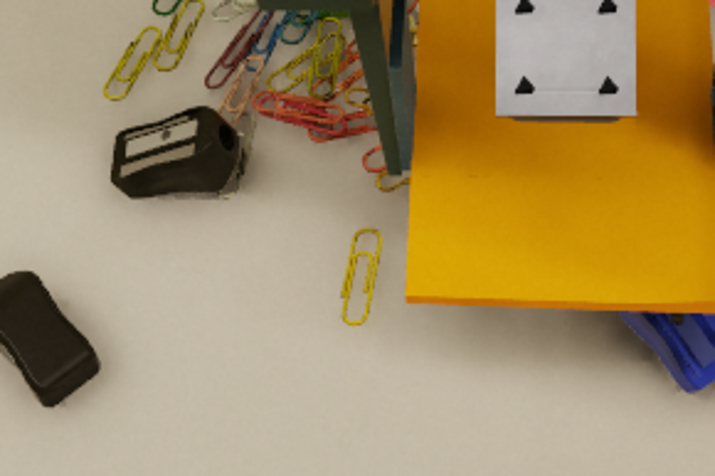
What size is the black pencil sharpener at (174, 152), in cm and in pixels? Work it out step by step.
Real size ≈ 3.7 cm
Edges: (113, 158), (238, 146)
Apparent size = √((238 − 113)² + (158 − 146)²) = 126 px
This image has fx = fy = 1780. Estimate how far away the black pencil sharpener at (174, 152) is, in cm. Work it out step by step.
Depth = focal length × real size / apparent size = 1780 × 3.7 / 126 = 52.3 cm
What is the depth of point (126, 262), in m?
0.502
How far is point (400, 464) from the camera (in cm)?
45.6
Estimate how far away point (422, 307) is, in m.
0.483
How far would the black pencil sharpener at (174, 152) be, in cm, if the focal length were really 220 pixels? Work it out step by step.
Depth = focal length × real size / apparent size = 220 × 3.7 / 126 = 6.5 cm
